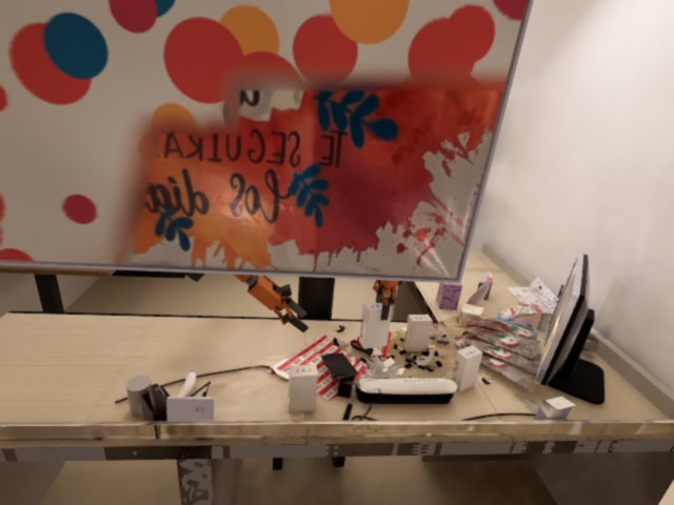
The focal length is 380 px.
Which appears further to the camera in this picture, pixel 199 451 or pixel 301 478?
pixel 301 478

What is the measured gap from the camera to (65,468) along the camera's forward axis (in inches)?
67.62

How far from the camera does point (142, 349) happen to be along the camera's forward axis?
4.372 feet

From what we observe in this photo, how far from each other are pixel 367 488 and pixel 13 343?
1.540 metres

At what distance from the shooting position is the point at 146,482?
169.1cm

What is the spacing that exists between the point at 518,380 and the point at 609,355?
0.491 m

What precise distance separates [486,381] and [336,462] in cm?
85.9

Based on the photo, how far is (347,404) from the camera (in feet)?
3.864

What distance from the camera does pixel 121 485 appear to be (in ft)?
5.475

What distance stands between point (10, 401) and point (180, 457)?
52.9 cm

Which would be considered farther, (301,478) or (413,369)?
(301,478)

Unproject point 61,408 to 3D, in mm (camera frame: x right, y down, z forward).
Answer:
(-778, 442, 1072)

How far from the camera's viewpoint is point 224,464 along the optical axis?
1.264 metres

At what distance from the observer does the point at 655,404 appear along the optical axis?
1.288m

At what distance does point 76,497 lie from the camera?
1.607 m

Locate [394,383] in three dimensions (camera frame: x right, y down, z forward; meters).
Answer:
(0.180, 0.412, 1.191)

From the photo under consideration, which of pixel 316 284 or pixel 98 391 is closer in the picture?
pixel 98 391
